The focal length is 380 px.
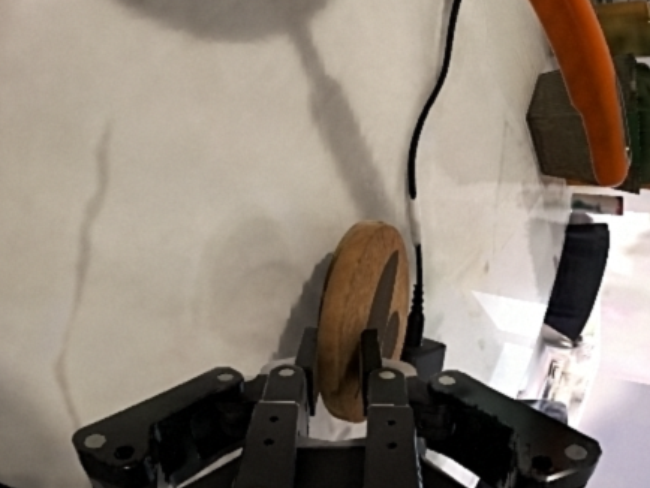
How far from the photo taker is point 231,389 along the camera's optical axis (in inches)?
4.25

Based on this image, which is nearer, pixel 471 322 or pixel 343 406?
pixel 343 406

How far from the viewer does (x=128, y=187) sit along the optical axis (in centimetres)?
14.1

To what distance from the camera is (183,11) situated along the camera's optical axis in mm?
139

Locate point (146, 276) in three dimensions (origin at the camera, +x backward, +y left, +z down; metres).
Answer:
(-0.151, 0.078, 0.015)

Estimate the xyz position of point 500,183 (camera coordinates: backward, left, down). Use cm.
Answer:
(-37.5, -19.2, -6.4)

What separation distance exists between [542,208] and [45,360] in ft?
1.936

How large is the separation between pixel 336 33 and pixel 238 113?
84mm

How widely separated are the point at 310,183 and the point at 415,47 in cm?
14.4

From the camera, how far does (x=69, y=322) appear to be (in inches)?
5.12

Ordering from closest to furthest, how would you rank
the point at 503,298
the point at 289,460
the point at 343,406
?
the point at 289,460
the point at 343,406
the point at 503,298

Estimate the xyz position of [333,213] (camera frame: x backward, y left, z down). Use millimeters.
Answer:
(-218, -5, -18)

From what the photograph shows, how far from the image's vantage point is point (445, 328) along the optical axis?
329mm

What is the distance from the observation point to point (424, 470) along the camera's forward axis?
75mm

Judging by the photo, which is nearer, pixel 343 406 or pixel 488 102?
pixel 343 406

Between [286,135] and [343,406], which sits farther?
[286,135]

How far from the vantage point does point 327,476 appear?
2.93 inches

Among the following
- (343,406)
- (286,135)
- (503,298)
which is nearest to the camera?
(343,406)

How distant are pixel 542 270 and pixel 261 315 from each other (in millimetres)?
512

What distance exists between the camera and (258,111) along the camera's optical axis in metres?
0.176

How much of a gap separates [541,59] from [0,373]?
67.4 cm

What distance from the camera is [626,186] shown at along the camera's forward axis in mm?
376

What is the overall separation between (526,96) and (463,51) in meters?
0.182
